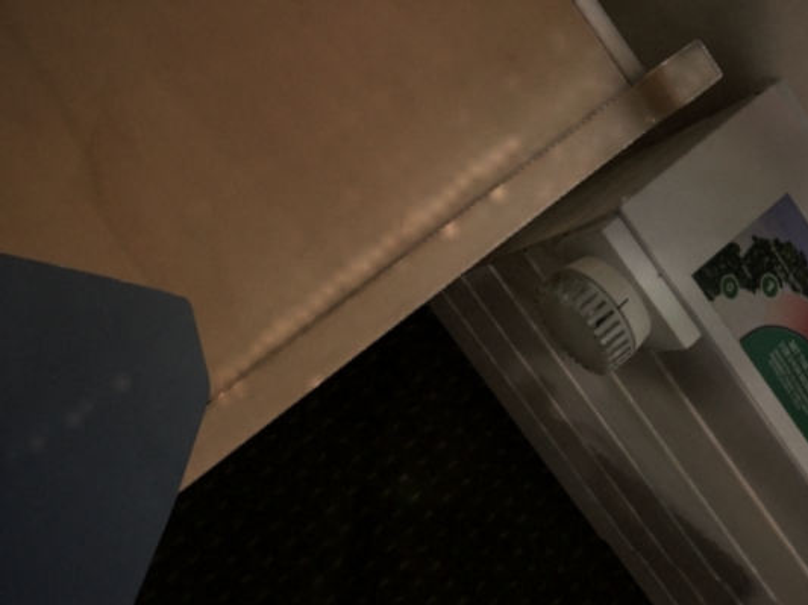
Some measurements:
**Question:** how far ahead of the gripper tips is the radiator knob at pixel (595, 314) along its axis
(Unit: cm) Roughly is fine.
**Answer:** Estimated 31 centimetres.

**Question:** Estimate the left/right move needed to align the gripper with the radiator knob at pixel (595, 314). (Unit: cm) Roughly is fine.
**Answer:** Probably 5 centimetres to the right.

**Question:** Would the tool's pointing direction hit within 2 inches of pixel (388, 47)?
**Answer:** No

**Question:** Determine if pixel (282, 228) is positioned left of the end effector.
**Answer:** Yes

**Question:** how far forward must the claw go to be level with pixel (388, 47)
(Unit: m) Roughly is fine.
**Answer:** Looks like 0.27 metres.

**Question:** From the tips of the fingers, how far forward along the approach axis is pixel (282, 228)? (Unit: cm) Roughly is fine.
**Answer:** 22 centimetres forward.

